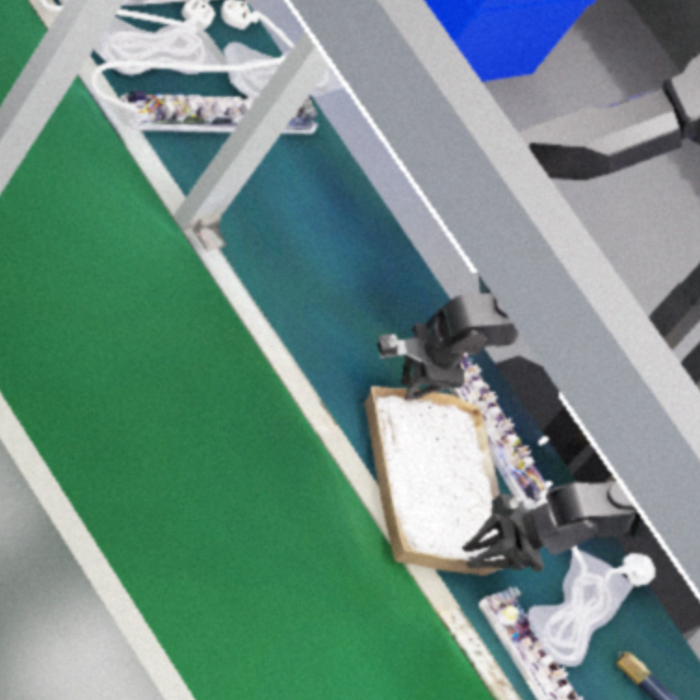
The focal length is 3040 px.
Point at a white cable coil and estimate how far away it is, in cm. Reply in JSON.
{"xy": [595, 578], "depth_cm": 455.4}
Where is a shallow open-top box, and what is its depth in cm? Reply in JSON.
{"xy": [387, 496], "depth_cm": 443.0}
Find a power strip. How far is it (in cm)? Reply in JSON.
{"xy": [192, 112], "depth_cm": 468.1}
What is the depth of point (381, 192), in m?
6.000
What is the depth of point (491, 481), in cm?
456.0
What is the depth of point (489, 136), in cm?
305.9
